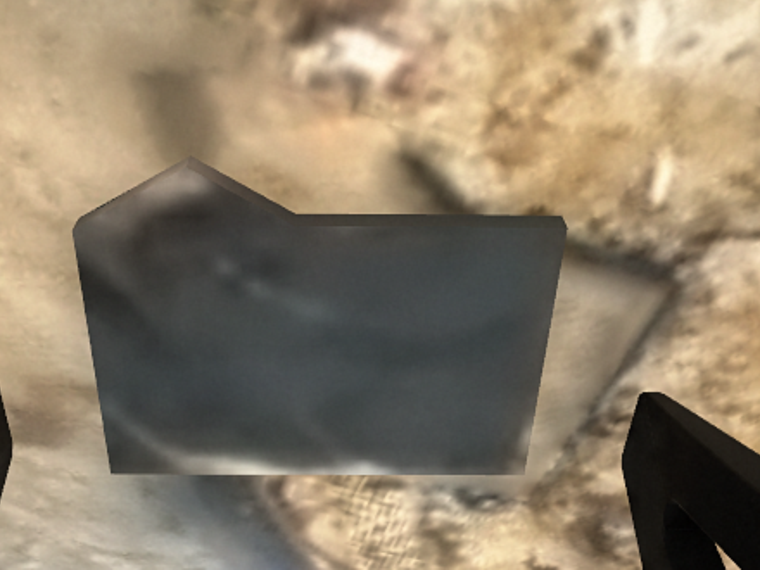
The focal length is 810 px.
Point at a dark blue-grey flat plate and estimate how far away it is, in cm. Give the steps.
Position in the image: (344, 323)
Endpoints: (84, 315), (552, 315)
Size in pixels = 552 - 84 = 468 px
Physical size ≈ 7.1 cm
Depth = focal length * physical size / size in pixels = 810 * 7.1 / 468 = 12.3 cm
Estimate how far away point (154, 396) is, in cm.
13.2
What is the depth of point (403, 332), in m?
0.125
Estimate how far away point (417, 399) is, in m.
0.132
